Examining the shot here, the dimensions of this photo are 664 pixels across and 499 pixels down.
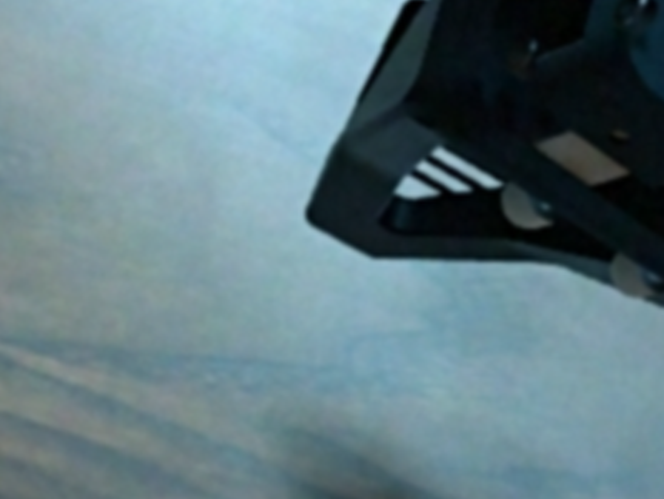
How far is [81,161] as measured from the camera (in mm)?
352

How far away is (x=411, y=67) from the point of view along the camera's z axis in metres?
0.18

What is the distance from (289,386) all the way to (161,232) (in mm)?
44

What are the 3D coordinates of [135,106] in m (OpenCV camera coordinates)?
(-0.044, -0.032, 0.359)

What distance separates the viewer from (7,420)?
0.33 metres

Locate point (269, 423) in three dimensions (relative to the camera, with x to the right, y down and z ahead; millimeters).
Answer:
(-13, 36, 333)

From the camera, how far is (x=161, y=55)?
1.196 feet

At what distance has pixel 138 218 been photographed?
34.8cm

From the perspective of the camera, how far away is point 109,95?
0.36 m

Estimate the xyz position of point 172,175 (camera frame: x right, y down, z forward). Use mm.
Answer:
(-35, -16, 353)

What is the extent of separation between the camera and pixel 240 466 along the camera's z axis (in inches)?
12.93

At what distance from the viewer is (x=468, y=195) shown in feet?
0.76

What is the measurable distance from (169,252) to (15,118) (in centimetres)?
4.6

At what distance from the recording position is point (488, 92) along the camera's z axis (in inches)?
6.44
